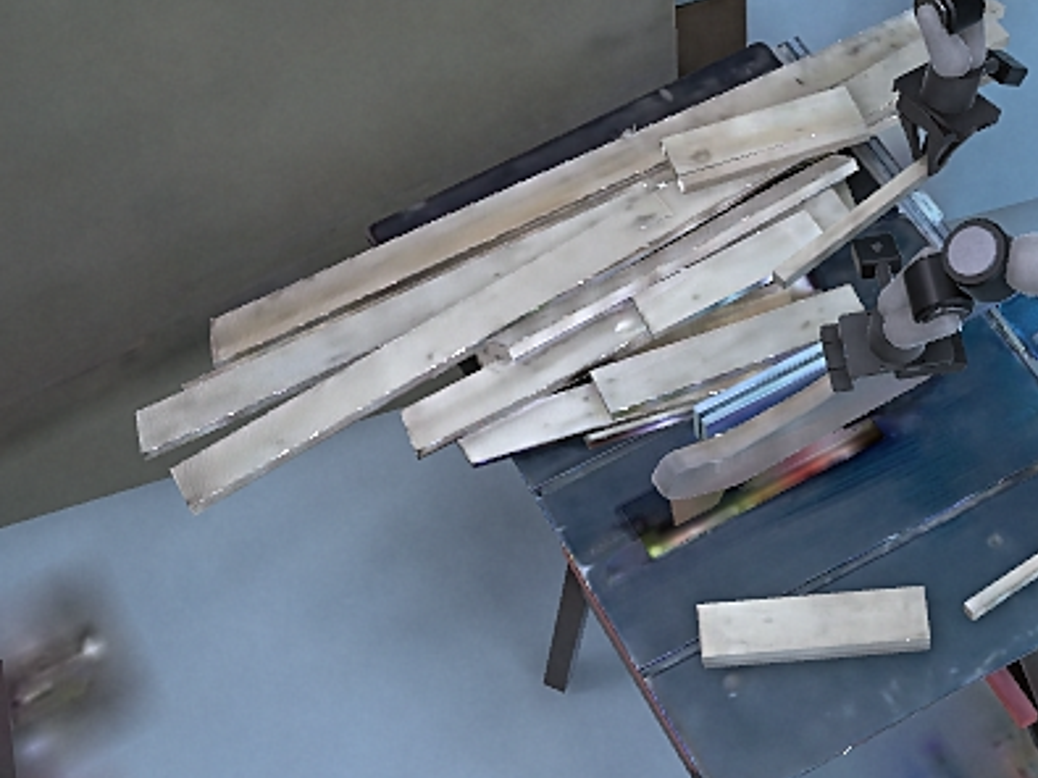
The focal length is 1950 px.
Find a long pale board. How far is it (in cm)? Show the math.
Position in the image: (279, 424)
Edge pixels: (181, 492), (717, 184)
Size in the image = √((717 - 181)² + (492 - 184)²) = 618 px
Actual size ≈ 72.7 cm
Distance from the camera = focal length · actual size / size in the image = 1950 · 72.7 / 618 = 229.4 cm
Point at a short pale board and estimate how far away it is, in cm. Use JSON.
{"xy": [742, 274], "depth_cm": 228.1}
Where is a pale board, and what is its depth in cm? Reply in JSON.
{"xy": [563, 416], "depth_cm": 223.0}
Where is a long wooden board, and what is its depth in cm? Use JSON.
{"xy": [361, 272], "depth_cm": 236.2}
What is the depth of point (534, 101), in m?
2.677
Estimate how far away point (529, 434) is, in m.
2.219
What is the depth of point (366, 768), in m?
2.882
